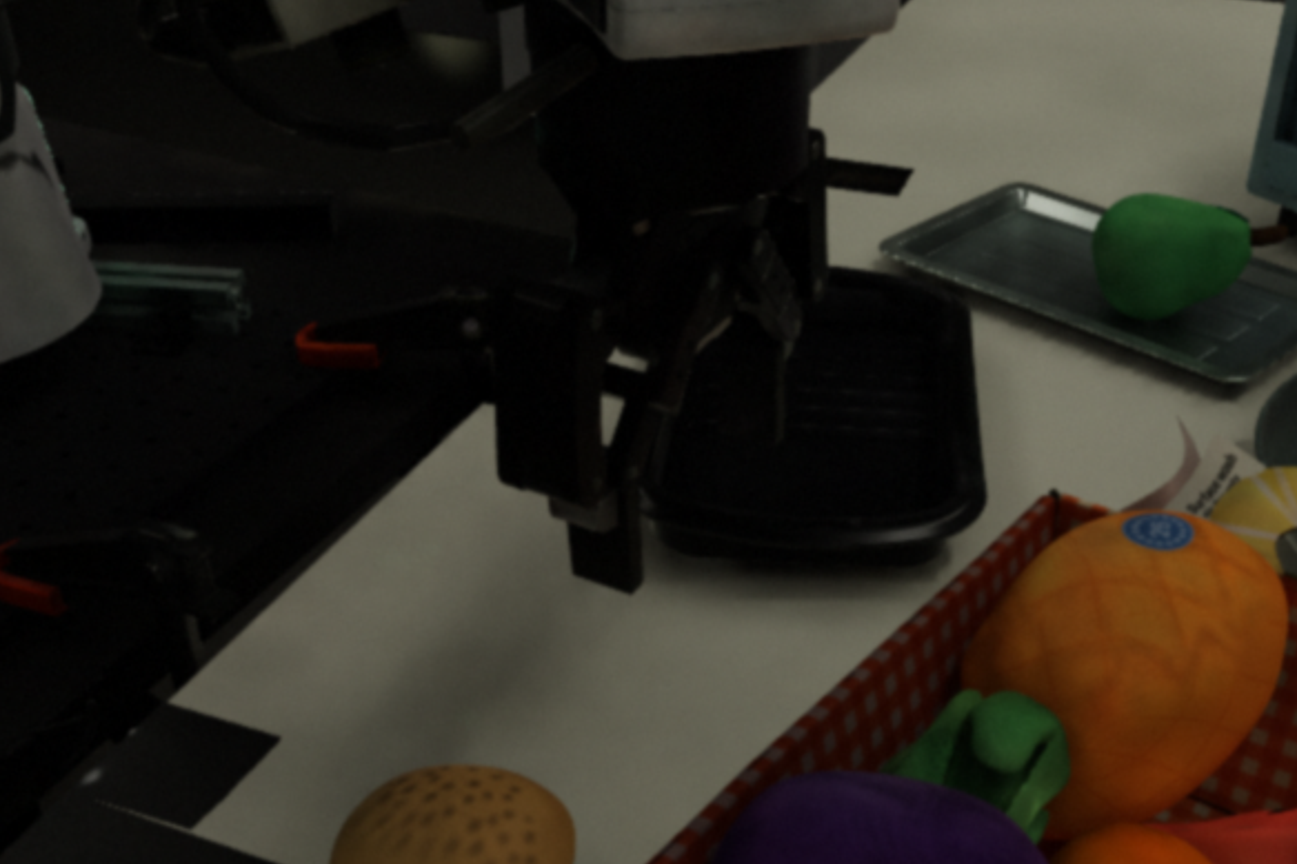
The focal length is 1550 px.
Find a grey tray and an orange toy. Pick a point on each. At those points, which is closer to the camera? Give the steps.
Grey tray: pixel (1004, 236), depth ≈ 92.4 cm
Orange toy: pixel (1096, 696), depth ≈ 42.1 cm
Depths: 42.1 < 92.4
Closer: orange toy
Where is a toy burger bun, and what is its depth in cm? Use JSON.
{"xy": [447, 842], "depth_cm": 41.8}
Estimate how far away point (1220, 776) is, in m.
0.509
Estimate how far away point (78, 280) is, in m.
0.702
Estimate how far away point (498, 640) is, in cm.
60.1
